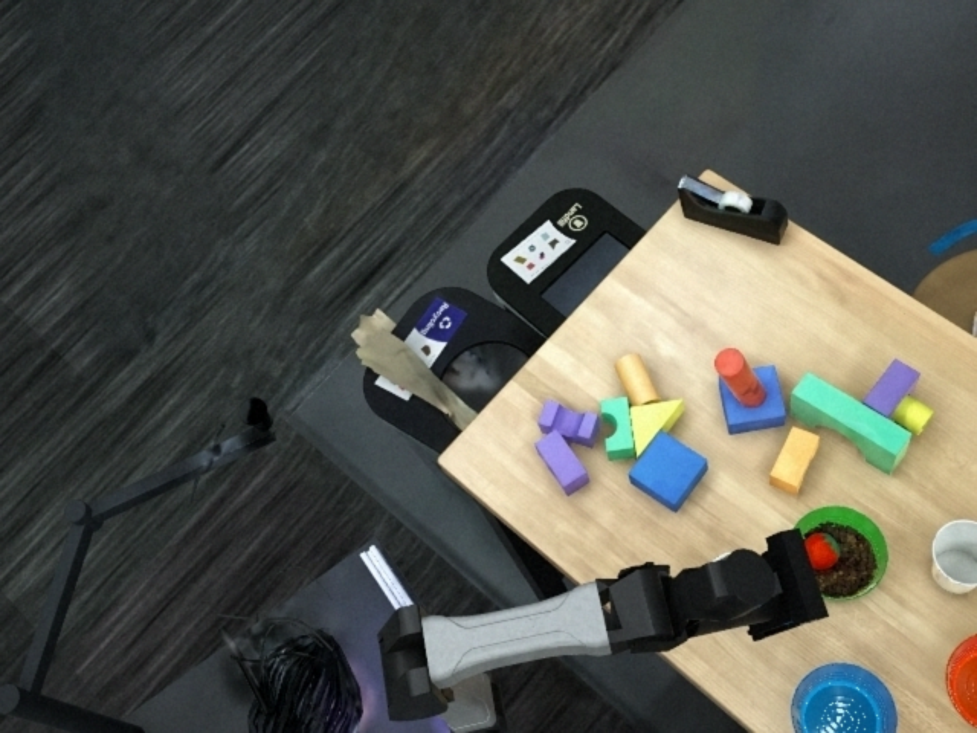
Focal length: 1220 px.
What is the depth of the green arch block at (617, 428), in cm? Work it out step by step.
Actual size ≈ 8.2 cm
Endpoints: (613, 398), (622, 459)
Apparent size = √((622 - 613)² + (459 - 398)²) = 62 px
Distance = focal length · actual size / apparent size = 1220 · 8.2 / 62 = 161.4 cm
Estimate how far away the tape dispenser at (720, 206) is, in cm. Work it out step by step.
Actual size ≈ 16.1 cm
Endpoints: (677, 193), (787, 226)
Apparent size = √((787 - 677)² + (226 - 193)²) = 115 px
Distance = focal length · actual size / apparent size = 1220 · 16.1 / 115 = 170.8 cm
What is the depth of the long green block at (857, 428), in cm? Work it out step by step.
Actual size ≈ 15.7 cm
Endpoints: (793, 390), (903, 456)
Apparent size = √((903 - 793)² + (456 - 390)²) = 128 px
Distance = focal length · actual size / apparent size = 1220 · 15.7 / 128 = 149.6 cm
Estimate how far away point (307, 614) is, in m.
1.767
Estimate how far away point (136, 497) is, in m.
1.548
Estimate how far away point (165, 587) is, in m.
2.775
